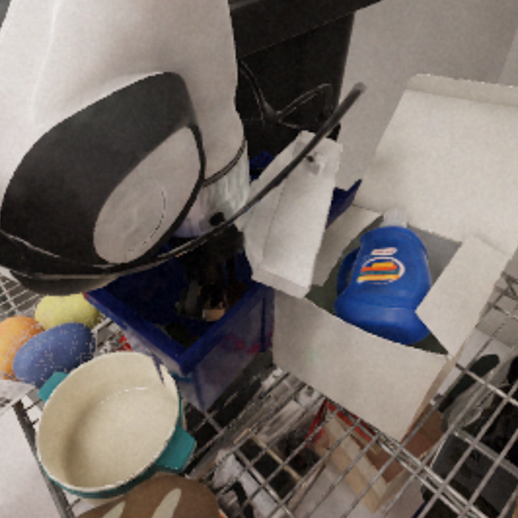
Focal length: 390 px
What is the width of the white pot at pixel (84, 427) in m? 0.134 m.
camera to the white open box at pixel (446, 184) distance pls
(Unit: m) 0.350 m.
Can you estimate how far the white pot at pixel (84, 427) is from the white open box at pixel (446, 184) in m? 0.415 m.
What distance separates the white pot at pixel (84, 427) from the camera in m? 0.395 m.
